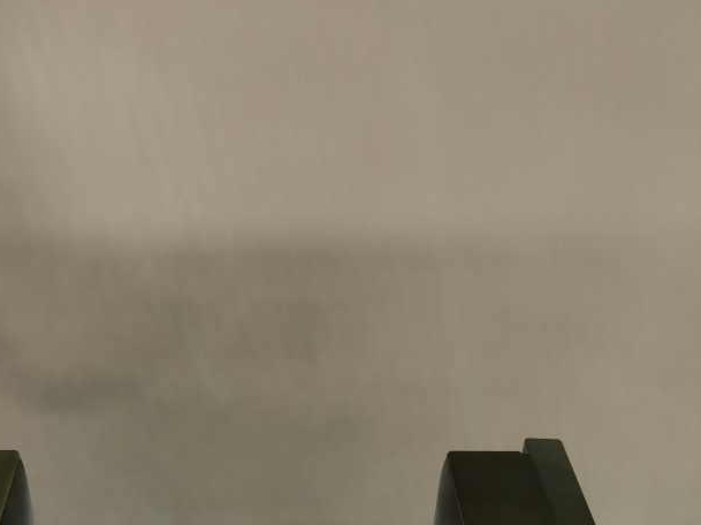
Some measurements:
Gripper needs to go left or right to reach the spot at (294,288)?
Right.
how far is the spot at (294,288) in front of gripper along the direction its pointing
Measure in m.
0.090m.
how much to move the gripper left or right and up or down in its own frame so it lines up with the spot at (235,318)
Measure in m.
Left by 0.003m / down by 0.036m.
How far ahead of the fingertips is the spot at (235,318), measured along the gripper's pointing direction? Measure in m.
0.090m.
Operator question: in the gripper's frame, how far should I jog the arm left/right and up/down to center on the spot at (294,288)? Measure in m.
Right by 0.011m / down by 0.027m.
